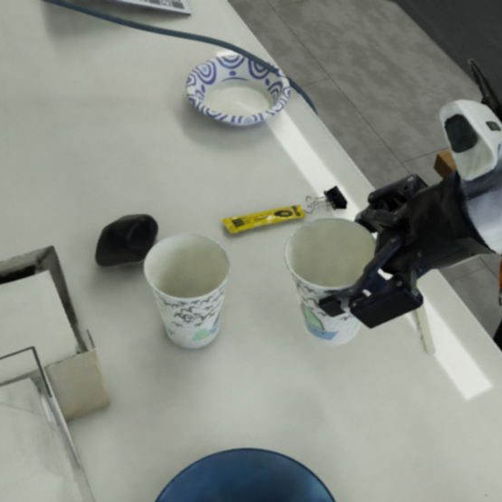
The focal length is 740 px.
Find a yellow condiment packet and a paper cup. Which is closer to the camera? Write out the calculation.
Yellow condiment packet: at (239, 221), depth: about 94.6 cm
Paper cup: at (198, 288), depth: about 84.2 cm
Depths: 84.2 < 94.6
Answer: paper cup
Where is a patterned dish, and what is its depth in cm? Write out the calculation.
Location: (250, 92)
Endpoints: (186, 90), (290, 90)
Size in pixels = 290 - 186 = 104 px
Physical size: about 14.9 cm
Distance = focal length * physical size / size in pixels = 740 * 14.9 / 104 = 106.0 cm
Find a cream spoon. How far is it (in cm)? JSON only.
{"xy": [423, 326], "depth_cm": 87.3}
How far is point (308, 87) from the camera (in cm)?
250.9
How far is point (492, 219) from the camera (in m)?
0.567
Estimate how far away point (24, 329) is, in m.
0.715
